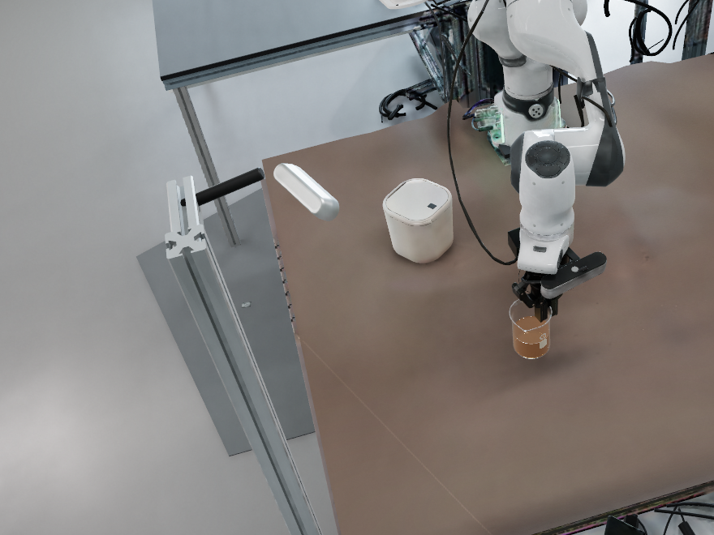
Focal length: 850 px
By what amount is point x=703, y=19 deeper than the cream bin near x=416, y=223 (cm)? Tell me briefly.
Approximately 111 centimetres.

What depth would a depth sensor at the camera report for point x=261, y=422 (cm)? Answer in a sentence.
I'd say 103 centimetres.

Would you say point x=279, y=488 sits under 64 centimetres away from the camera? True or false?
false

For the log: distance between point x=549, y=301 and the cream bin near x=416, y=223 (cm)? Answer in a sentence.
I'd say 35 centimetres.

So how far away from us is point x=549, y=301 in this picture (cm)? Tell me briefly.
Close to 153 centimetres.

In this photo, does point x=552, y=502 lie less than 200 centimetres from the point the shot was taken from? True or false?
true

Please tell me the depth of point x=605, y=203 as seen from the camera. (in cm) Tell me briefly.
188 centimetres or so.

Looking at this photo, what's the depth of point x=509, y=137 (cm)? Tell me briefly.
Roughly 203 centimetres from the viewpoint.

